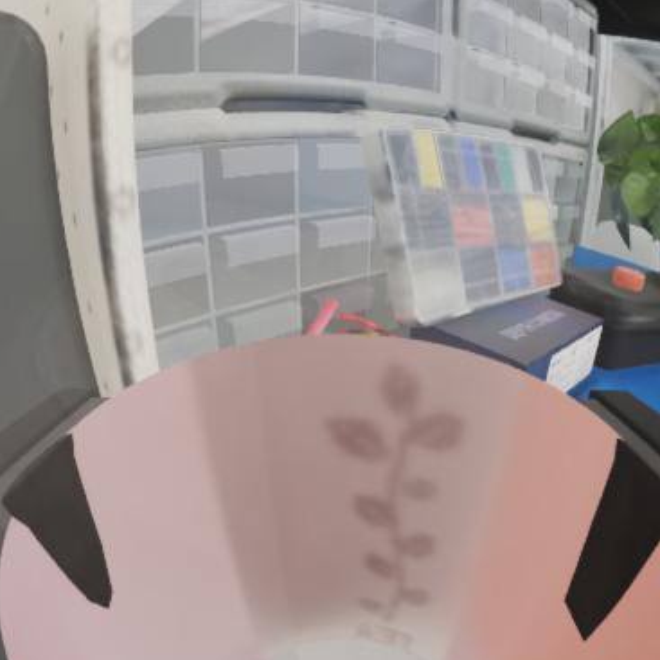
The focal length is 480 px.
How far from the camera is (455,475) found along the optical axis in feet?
0.242

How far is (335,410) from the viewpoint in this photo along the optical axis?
7.7 centimetres

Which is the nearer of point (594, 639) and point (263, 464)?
point (594, 639)

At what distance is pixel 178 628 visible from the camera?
0.070m

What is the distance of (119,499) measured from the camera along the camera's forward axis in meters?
0.058

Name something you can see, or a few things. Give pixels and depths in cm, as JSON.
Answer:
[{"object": "clear bottle", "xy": [461, 15], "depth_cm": 4.3}]

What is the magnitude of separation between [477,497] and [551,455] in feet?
0.058

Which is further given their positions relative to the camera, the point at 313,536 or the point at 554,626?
the point at 313,536

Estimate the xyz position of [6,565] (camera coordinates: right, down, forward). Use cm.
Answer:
(-2.9, 1.9, 3.3)

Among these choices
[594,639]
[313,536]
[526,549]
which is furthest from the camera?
[313,536]

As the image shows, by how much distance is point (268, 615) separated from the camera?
0.091 meters

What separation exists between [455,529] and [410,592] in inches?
0.92

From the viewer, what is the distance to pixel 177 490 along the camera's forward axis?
0.225ft

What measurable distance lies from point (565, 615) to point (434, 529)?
0.100ft

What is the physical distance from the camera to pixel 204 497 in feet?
0.240

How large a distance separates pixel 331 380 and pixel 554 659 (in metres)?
0.055

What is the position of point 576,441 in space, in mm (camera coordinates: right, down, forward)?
(31, 13, 54)

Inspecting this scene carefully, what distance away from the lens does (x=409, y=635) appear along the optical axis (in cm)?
9.4
